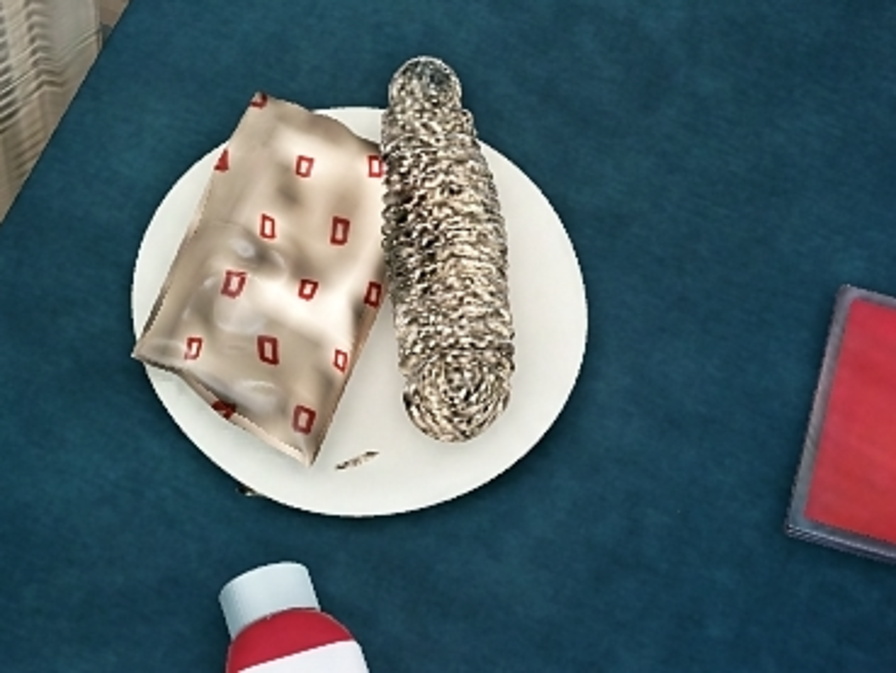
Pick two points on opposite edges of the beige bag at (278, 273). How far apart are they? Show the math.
Actual size ≈ 9.3 cm
Edge pixels: (185, 233), (375, 316)
Size in pixels = √((375 - 185)² + (316 - 233)²) = 207 px
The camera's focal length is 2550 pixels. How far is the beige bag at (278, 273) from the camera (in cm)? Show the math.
Distance from the camera = focal length · actual size / size in pixels = 2550 · 9.3 / 207 = 114.6 cm
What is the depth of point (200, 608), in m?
1.11
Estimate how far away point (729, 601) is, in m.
1.12
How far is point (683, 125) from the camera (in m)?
1.23
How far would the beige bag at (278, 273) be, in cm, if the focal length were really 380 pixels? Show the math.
Distance from the camera = focal length · actual size / size in pixels = 380 · 9.3 / 207 = 17.1 cm
